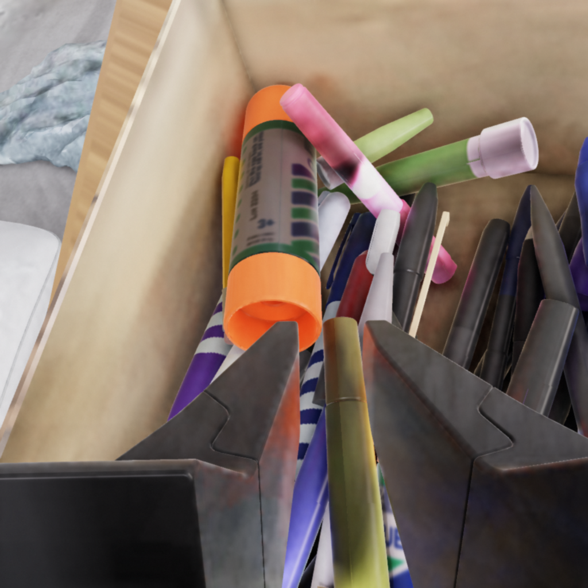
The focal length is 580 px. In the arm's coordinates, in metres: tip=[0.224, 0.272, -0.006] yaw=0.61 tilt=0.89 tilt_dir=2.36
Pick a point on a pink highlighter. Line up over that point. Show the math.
Pink highlighter: at (311, 124)
Where the gripper would land: (355, 400)
Offset right in the picture ≈ -0.008 m
Offset up in the picture ≈ 0.085 m
Picture right, in the arm's axes = (cos(yaw), sin(yaw)) = (cos(0.61), sin(0.61)) = (0.820, 0.573)
Picture up, in the arm's axes = (-sin(yaw), cos(yaw)) = (-0.573, 0.820)
Move = offset right * picture right + offset up * picture up = -0.008 * (0.820, 0.573) + 0.085 * (-0.573, 0.820) = (-0.055, 0.065) m
New position = tip + move = (0.224, 0.272) + (-0.055, 0.065) = (0.169, 0.337) m
Length of the move = sqrt((-0.055)^2 + 0.065^2) = 0.085 m
Lined up already (within 0.02 m)? 0.085 >= 0.02, so no
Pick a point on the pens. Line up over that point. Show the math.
Pens: at (506, 152)
Where the gripper would land: (355, 400)
Offset right in the picture ≈ 0.051 m
Offset up in the picture ≈ 0.079 m
Picture right, in the arm's axes = (cos(yaw), sin(yaw)) = (cos(0.61), sin(0.61)) = (0.820, 0.573)
Picture up, in the arm's axes = (-sin(yaw), cos(yaw)) = (-0.573, 0.820)
Move = offset right * picture right + offset up * picture up = 0.051 * (0.820, 0.573) + 0.079 * (-0.573, 0.820) = (-0.003, 0.094) m
New position = tip + move = (0.224, 0.272) + (-0.003, 0.094) = (0.221, 0.366) m
Length of the move = sqrt((-0.003)^2 + 0.094^2) = 0.094 m
Lined up already (within 0.02 m)? 0.094 >= 0.02, so no
